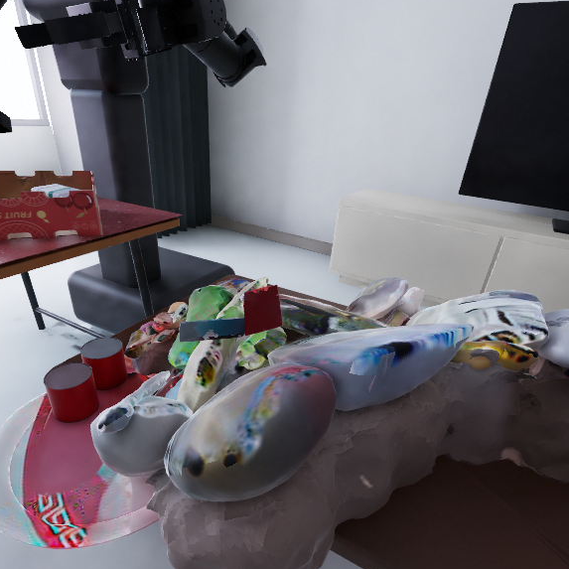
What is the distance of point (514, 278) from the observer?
5.229 feet

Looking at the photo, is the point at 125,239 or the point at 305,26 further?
the point at 305,26

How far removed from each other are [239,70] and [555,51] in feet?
4.267

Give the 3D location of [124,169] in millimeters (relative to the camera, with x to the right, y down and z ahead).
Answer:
(-468, -329, 1121)

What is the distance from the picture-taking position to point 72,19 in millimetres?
534

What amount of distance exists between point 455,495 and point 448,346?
8.75 inches

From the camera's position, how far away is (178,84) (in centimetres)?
228.5

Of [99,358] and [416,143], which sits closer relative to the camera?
[99,358]

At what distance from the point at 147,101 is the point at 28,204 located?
1.672 meters

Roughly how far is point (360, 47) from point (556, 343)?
1975 millimetres

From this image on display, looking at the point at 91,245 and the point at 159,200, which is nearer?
the point at 91,245

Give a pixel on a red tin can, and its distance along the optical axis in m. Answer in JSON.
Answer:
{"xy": [74, 403], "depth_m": 0.550}

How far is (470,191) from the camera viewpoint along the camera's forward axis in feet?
5.836

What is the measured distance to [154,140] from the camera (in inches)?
89.80

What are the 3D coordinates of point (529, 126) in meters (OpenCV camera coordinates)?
(0.983, -0.623, 1.606)

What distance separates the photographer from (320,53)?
214.5 cm

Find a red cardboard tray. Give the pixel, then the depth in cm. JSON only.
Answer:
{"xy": [14, 218], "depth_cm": 71.8}

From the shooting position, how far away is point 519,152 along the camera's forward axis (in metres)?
1.646

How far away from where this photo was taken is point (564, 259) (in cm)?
149.0
